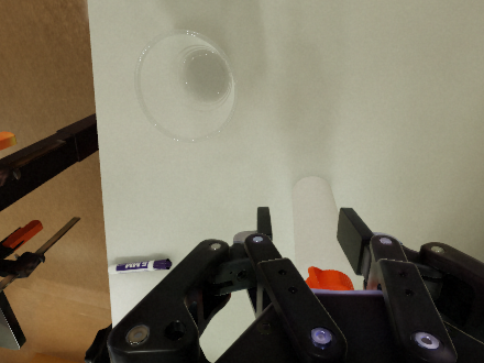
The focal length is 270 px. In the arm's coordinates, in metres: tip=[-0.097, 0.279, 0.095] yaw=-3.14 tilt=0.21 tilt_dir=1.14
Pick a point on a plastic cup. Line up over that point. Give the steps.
Plastic cup: at (188, 91)
Going straight down, the gripper lands at: (292, 126)
Error right in the picture ~ -0.125 m
Error up in the picture ~ 0.038 m
Picture right, in the arm's axes = (cos(yaw), sin(yaw)) = (cos(-3.14), sin(-3.14)) = (-1.000, -0.002)
Picture up, in the arm's axes = (-sin(yaw), cos(yaw)) = (0.002, -1.000)
Move = error right * picture right + error up * picture up = -0.125 * (-1.000, -0.002) + 0.038 * (0.002, -1.000) = (0.125, -0.038) m
Target = tip + move = (-0.097, 0.279) + (0.125, -0.038) = (0.028, 0.241) m
Length of the move = sqrt(0.125**2 + (-0.038)**2) = 0.131 m
Lined up already (within 0.02 m)? 0.131 >= 0.02, so no
